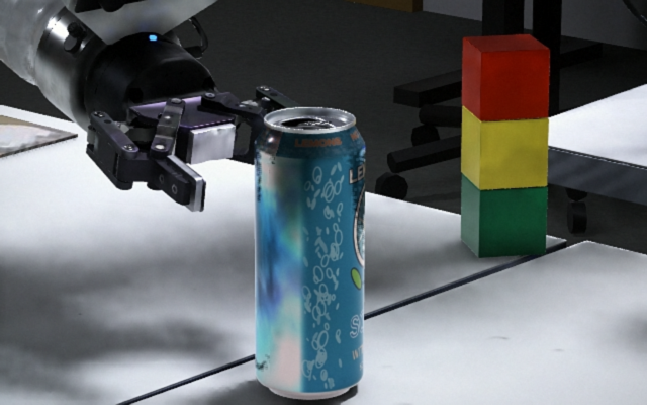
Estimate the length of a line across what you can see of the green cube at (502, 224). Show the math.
Real size ≈ 5.0 cm
Edges: (502, 257), (504, 188)
Size in pixels = √((504 − 502)² + (257 − 188)²) = 69 px
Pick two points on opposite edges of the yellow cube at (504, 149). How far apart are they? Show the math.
Real size ≈ 4.9 cm
Edges: (503, 188), (505, 120)
Size in pixels = √((505 − 503)² + (188 − 120)²) = 68 px
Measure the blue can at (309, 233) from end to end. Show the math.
Real size ≈ 17.4 cm
Edges: (309, 107), (309, 399)
Size in pixels = 399 − 107 = 292 px
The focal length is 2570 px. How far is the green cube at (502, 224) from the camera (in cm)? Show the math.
Distance from the camera = focal length × real size ÷ size in pixels = 2570 × 5.0 ÷ 69 = 186.2 cm
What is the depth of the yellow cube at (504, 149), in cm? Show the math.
Distance from the camera = focal length × real size ÷ size in pixels = 2570 × 4.9 ÷ 68 = 185.2 cm
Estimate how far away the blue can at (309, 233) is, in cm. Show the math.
Distance from the camera = focal length × real size ÷ size in pixels = 2570 × 17.4 ÷ 292 = 153.1 cm
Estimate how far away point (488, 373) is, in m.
1.585
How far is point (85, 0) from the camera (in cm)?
160.9
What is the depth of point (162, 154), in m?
1.564
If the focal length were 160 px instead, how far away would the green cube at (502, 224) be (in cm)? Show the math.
Distance from the camera = focal length × real size ÷ size in pixels = 160 × 5.0 ÷ 69 = 11.6 cm
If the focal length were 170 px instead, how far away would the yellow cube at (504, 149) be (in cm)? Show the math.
Distance from the camera = focal length × real size ÷ size in pixels = 170 × 4.9 ÷ 68 = 12.3 cm
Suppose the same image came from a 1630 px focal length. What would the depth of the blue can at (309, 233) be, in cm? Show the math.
Distance from the camera = focal length × real size ÷ size in pixels = 1630 × 17.4 ÷ 292 = 97.1 cm
